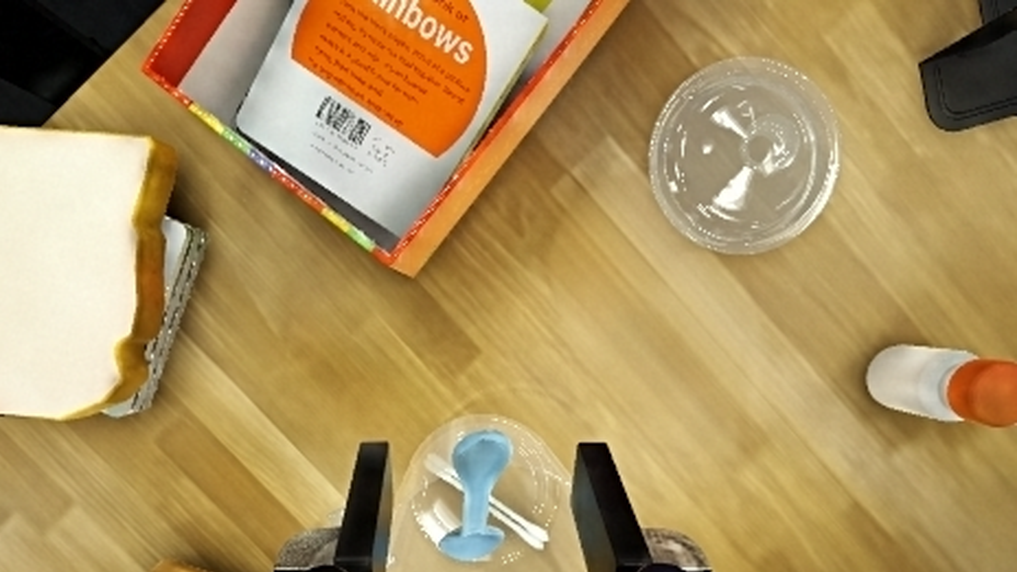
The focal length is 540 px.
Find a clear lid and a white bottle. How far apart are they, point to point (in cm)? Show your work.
Clear lid: pixel (763, 187), depth ≈ 25.5 cm
White bottle: pixel (923, 380), depth ≈ 24.7 cm
Gap across the image ≈ 11.3 cm
Depth gap = 25.5 − 24.7 = 0.8 cm
Straight-line distance = √(gap across the image² + depth gap²) = √(11.3² + 0.8²) = 11.3 cm
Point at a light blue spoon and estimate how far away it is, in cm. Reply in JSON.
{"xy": [476, 481], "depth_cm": 19.3}
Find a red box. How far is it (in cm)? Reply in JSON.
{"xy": [218, 38], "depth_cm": 19.8}
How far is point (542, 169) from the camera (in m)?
0.274
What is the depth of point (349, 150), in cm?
22.3
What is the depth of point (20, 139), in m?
0.241
